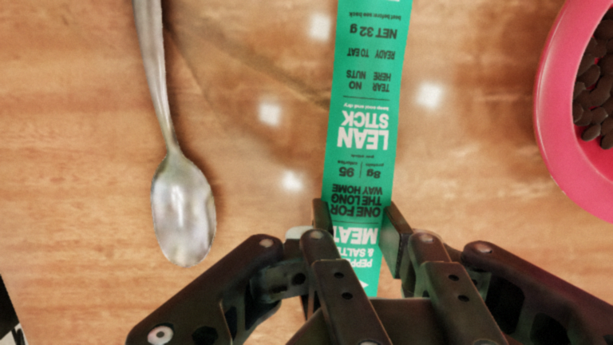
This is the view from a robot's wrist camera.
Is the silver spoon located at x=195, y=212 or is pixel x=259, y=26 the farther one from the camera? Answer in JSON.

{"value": "silver spoon located at x=195, y=212"}

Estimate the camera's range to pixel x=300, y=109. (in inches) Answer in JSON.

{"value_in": 8}

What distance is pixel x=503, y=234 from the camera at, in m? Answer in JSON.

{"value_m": 0.22}

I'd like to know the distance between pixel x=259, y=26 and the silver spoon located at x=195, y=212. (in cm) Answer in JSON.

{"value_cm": 12}

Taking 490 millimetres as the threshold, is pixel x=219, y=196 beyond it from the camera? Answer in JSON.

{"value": false}

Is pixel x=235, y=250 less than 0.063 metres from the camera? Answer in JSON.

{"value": false}

